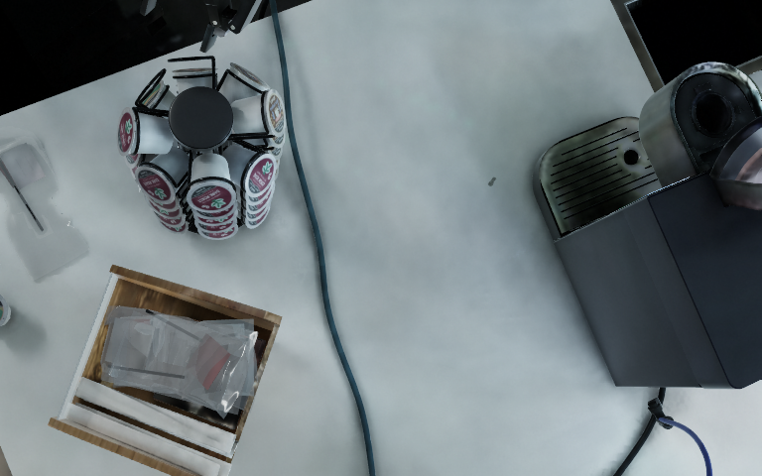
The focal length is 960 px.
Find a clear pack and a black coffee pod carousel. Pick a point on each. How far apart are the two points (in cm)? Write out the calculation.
Clear pack: at (169, 366), depth ≈ 92.6 cm
Black coffee pod carousel: at (193, 121), depth ≈ 97.3 cm
Difference in the image plane ≈ 24.1 cm
Depth difference = 97.3 − 92.6 = 4.7 cm
Total distance = √(difference in the image plane² + depth difference²) = √(24.1² + 4.7²) = 24.6 cm
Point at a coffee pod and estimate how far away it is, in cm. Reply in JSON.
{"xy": [161, 183], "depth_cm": 100.3}
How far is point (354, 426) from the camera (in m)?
1.290
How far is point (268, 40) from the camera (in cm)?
134.9
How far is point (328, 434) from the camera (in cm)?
128.3
